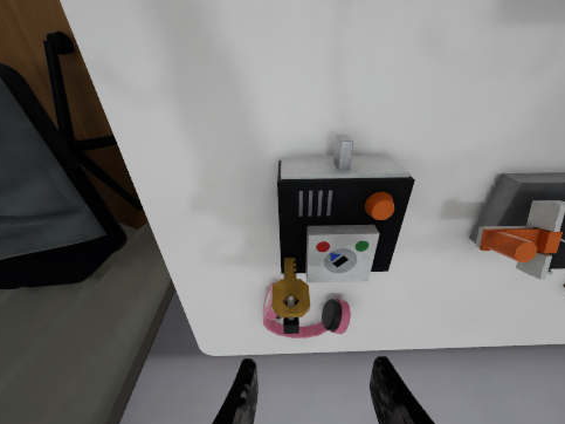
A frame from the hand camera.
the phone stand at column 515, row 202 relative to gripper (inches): 8 right, 2 up, 6 forward
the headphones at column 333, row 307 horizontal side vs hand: right
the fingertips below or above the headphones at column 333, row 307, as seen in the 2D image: below
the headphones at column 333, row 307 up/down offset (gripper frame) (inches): 4 down
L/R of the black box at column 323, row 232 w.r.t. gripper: right
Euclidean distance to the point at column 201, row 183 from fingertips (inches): 8
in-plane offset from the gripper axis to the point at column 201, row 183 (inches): 4 left, 2 up
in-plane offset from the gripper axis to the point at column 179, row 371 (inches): 9 left, 12 down
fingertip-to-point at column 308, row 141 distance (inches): 7
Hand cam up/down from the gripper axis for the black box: up
